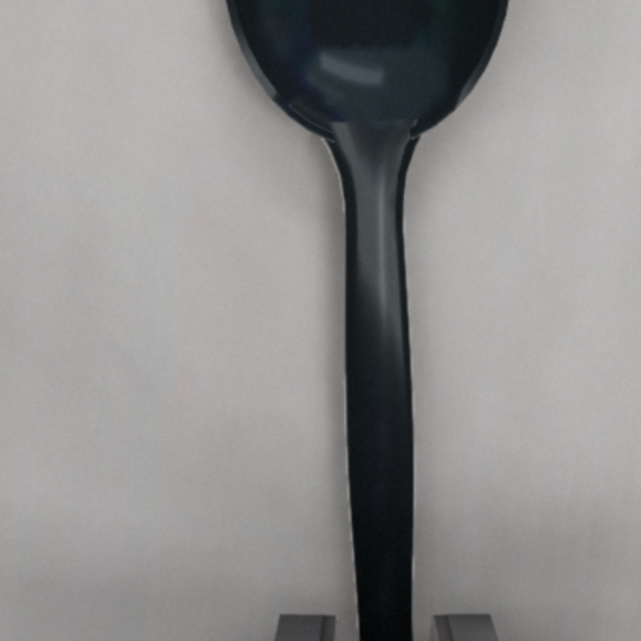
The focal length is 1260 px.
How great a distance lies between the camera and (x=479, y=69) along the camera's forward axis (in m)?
0.134

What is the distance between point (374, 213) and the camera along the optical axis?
13.5cm

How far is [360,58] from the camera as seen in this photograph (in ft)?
0.454

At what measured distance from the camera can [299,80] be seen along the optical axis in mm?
136

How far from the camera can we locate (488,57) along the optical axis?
0.133 meters

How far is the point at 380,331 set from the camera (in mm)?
137

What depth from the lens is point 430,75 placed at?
0.447 ft

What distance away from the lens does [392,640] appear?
0.471 feet
